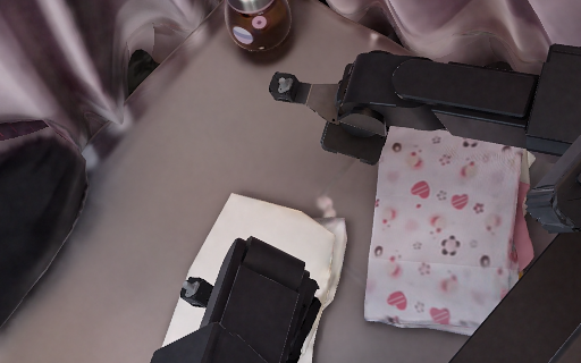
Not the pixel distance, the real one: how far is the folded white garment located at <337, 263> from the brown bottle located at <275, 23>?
About 0.32 m, straight-line.

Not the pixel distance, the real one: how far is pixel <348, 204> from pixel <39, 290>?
About 0.39 m, straight-line.

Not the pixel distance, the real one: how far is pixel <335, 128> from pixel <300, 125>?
About 0.22 m, straight-line.

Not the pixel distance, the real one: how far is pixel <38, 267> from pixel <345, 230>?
About 0.37 m, straight-line.

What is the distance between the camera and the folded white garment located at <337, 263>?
1.59 m from the camera.

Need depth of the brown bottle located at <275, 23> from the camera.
The camera is 1.69 m from the brown bottle located at <275, 23>.

